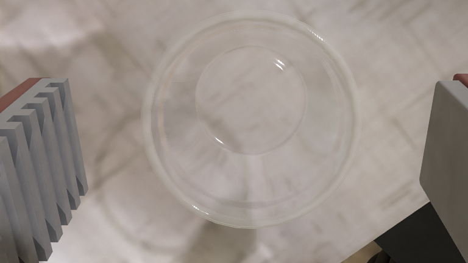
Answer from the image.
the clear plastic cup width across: 0.044 m.
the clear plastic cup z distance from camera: 0.134 m.
